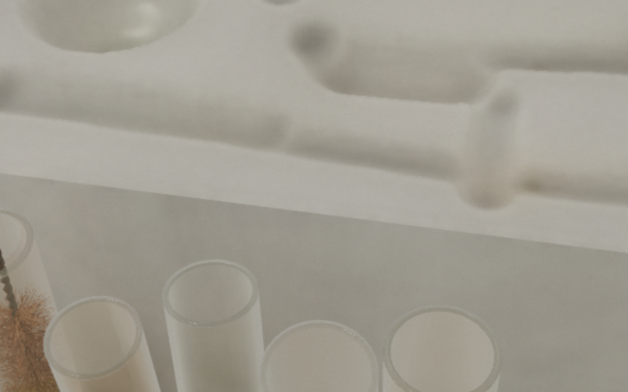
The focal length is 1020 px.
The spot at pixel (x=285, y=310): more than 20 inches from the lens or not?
No

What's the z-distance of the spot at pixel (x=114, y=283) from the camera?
15.7 inches

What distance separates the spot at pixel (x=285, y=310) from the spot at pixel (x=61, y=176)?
3.9 inches

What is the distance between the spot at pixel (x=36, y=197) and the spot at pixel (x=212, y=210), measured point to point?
2.7 inches

